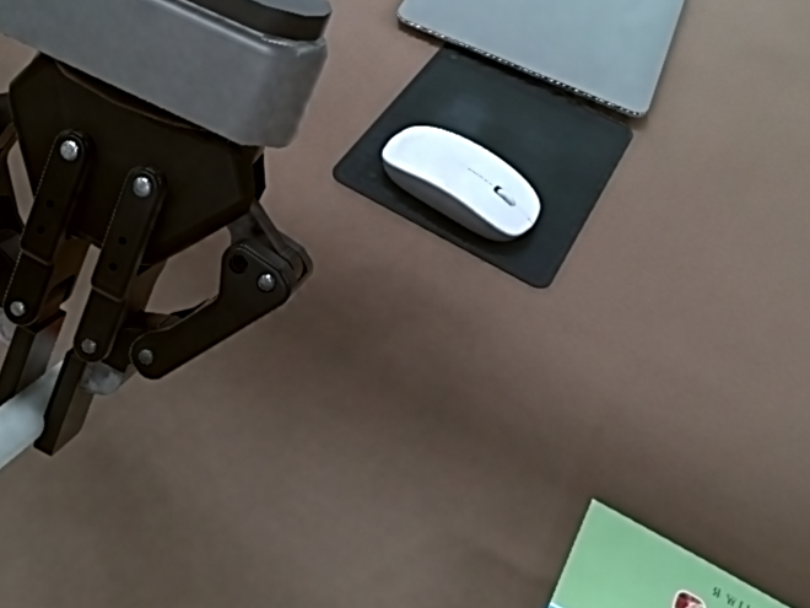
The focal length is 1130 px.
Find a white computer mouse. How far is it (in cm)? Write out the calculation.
Position in the image: (474, 193)
Endpoints: (392, 138), (533, 223)
Apparent span = sqrt((533 - 392)^2 + (223 - 138)^2) = 165 px
Actual span: about 11.2 cm
Depth = focal length * actual span / apparent span = 1130 * 11.2 / 165 = 76.7 cm
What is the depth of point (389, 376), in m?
0.652
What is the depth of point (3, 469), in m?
0.560
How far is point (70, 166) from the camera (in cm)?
33.7
